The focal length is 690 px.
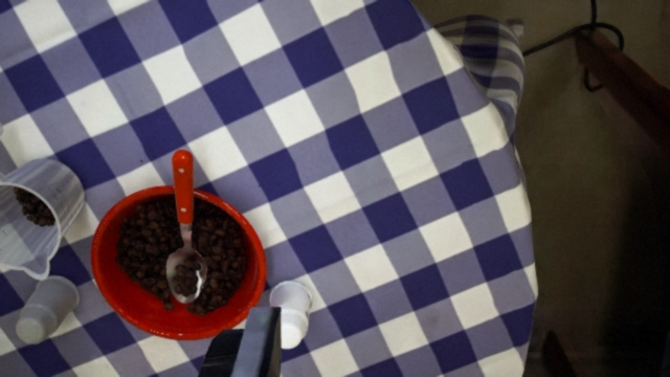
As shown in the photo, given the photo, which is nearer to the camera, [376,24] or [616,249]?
[376,24]

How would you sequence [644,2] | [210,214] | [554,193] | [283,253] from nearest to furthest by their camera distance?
[210,214] < [283,253] < [644,2] < [554,193]

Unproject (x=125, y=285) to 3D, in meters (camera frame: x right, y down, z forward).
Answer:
(-0.206, 0.095, 0.681)

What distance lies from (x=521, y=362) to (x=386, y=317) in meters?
0.157

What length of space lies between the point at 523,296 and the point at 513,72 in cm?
24.8

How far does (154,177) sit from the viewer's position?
26.50 inches

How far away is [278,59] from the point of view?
2.061ft

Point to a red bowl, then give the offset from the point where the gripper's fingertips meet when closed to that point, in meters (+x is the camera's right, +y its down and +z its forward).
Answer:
(118, 286), offset (-0.240, 0.063, 0.506)

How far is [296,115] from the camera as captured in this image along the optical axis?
64.8 cm

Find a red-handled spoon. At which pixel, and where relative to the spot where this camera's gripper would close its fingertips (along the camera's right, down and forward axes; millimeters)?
(186, 202), offset (-162, -20, 446)

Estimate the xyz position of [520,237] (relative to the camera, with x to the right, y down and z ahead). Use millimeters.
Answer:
(185, 49, 693)

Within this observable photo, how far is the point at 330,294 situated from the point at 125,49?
31.4cm

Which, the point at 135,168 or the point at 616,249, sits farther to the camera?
the point at 616,249

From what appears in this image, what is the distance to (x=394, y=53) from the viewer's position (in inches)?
24.62

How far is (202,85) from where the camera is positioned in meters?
0.638

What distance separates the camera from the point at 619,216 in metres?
1.499

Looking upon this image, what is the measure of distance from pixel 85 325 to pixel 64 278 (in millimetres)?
60

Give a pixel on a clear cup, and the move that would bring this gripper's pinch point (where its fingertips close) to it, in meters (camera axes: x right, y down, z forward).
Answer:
(17,244), offset (-0.325, 0.020, 0.476)

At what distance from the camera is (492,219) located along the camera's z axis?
686 mm

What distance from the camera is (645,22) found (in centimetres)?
134.3

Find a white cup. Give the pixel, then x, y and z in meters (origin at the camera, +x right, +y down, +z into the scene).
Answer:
[29, 326], at (-0.288, 0.130, 0.655)
